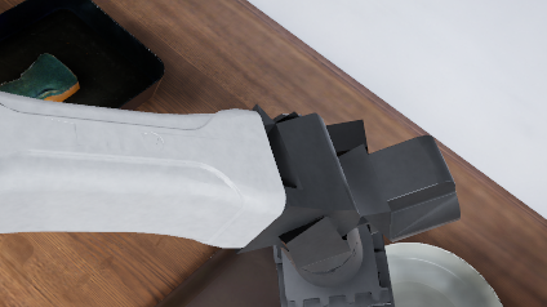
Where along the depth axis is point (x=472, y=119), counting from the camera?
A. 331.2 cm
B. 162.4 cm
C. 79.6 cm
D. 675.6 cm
C.
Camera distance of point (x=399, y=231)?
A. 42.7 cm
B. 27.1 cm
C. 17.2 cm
A.
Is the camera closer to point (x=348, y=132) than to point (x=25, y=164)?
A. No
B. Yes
A.
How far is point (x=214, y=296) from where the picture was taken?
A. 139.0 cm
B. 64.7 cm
B.
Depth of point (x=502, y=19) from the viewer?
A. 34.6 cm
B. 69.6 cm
B.
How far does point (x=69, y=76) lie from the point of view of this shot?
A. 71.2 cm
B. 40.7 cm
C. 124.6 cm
A.
